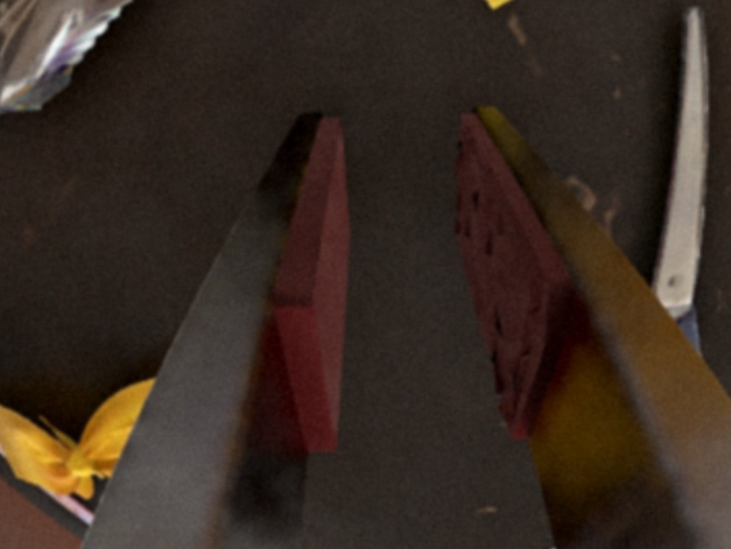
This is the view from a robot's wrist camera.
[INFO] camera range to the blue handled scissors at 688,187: 4.0 inches
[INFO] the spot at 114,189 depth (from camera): 4.4 inches
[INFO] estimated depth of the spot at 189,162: 4.3 inches
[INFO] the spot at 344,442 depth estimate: 5.7 inches
